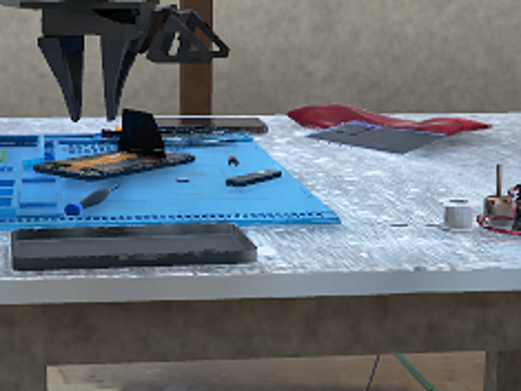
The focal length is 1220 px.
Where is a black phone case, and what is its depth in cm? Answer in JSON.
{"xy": [96, 249], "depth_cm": 86.9}
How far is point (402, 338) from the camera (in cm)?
91.5
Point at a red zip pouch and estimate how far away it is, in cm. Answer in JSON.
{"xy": [457, 125], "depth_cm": 139.8}
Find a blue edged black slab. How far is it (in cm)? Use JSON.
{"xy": [375, 138], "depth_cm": 137.6}
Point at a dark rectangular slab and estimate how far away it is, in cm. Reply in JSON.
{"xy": [136, 136], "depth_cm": 119.9}
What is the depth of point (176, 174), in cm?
115.9
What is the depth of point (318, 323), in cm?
90.4
